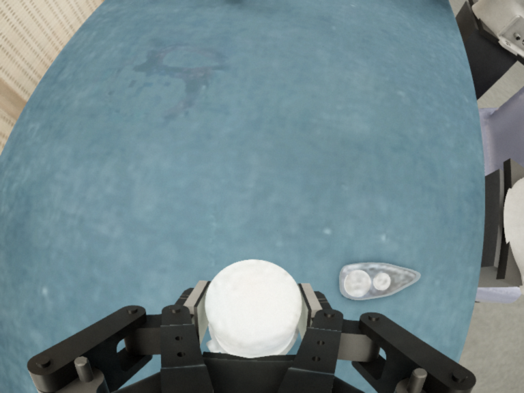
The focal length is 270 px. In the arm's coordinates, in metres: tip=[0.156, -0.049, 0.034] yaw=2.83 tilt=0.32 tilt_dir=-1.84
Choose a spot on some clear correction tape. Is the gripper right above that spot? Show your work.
Clear correction tape: at (360, 279)
Spot straight below the gripper: (255, 296)
Error right in the picture ~ 0.093 m
Error up in the picture ~ 0.008 m
Picture right, in the arm's axes = (cos(yaw), sin(yaw)) = (cos(2.83), sin(2.83)) = (-0.952, 0.307)
Picture up, in the arm's axes = (-sin(yaw), cos(yaw)) = (-0.307, -0.952)
Move = error right * picture right + error up * picture up = 0.093 * (-0.952, 0.307) + 0.008 * (-0.307, -0.952) = (-0.091, 0.021) m
New position = tip + move = (0.156, -0.049) + (-0.091, 0.021) = (0.065, -0.028) m
Length of the move = sqrt((-0.091)**2 + 0.021**2) = 0.093 m
Lined up (within 0.02 m)? 0.093 >= 0.02, so no
